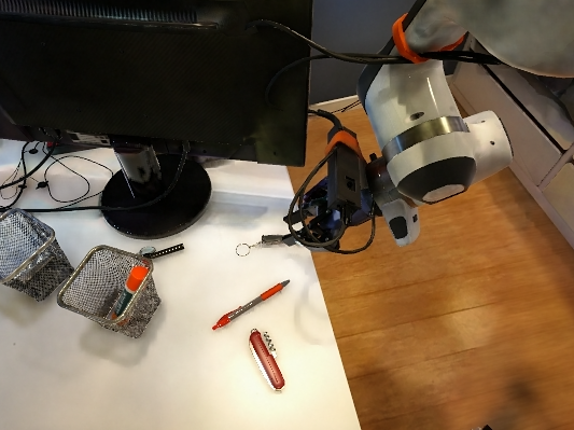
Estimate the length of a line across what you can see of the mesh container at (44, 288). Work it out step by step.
Real size ≈ 10.0 cm
Edges: (0, 283), (43, 222)
Apparent size = √((43 − 0)² + (283 − 222)²) = 75 px
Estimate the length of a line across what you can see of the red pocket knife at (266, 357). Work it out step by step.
Real size ≈ 9.6 cm
Edges: (253, 328), (281, 389)
Apparent size = √((281 − 253)² + (389 − 328)²) = 67 px
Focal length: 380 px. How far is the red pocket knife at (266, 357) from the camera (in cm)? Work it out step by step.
Depth = focal length × real size / apparent size = 380 × 9.6 / 67 = 54.4 cm
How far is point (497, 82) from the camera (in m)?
1.821
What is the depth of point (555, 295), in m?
1.441
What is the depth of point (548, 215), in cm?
165.5
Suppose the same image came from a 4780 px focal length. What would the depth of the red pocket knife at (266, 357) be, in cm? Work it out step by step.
Depth = focal length × real size / apparent size = 4780 × 9.6 / 67 = 684.9 cm
